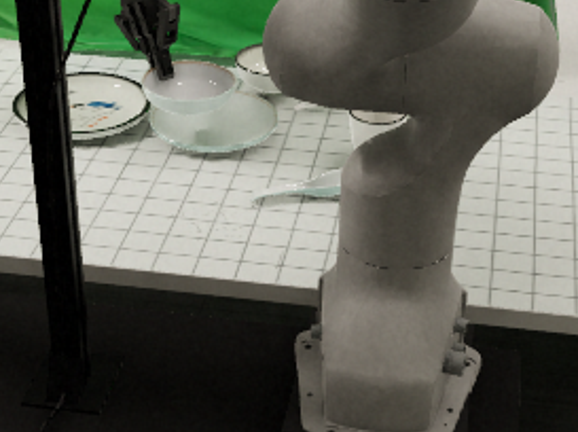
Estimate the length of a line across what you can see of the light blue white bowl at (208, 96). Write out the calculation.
Actual size ≈ 12.6 cm
Opposite edges: (143, 88), (235, 88)
Size in pixels = 235 − 143 = 92 px
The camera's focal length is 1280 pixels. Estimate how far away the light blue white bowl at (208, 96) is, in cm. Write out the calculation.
Depth = focal length × actual size / size in pixels = 1280 × 12.6 / 92 = 175.3 cm
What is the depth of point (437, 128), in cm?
109.8
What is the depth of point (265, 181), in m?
1.618
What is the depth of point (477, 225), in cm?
153.5
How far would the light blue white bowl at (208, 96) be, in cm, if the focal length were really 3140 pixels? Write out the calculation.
Depth = focal length × actual size / size in pixels = 3140 × 12.6 / 92 = 430.0 cm
